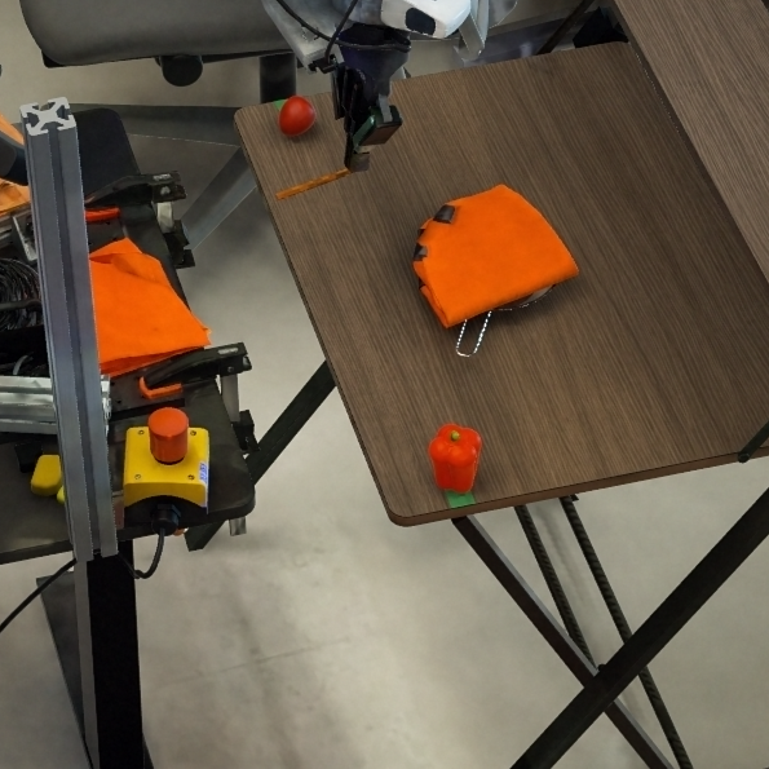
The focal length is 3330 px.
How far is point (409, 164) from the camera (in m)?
3.52
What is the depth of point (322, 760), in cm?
383.4
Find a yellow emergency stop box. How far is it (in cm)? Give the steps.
Position in the image: (167, 482)
Endpoints: (124, 471), (209, 471)
Size in pixels = 209 - 124 = 85 px
True size ≈ 7.8 cm
Distance = focal length * true size / size in pixels = 3330 * 7.8 / 85 = 305.6 cm
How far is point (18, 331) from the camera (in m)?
3.18
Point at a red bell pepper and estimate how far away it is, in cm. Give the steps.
Position in the image: (459, 452)
Endpoints: (445, 489), (460, 426)
Size in pixels = sqrt((460 - 445)^2 + (489 - 426)^2) = 65 px
True size ≈ 6.4 cm
Distance = focal length * true size / size in pixels = 3330 * 6.4 / 65 = 327.9 cm
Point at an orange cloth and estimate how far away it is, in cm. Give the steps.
Position in the image: (515, 242)
Endpoints: (418, 277), (549, 224)
Size in pixels = sqrt((549 - 418)^2 + (277 - 224)^2) = 141 px
True size ≈ 14.8 cm
Distance = focal length * true size / size in pixels = 3330 * 14.8 / 141 = 349.5 cm
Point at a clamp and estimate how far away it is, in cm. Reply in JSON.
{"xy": [225, 356], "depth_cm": 318.6}
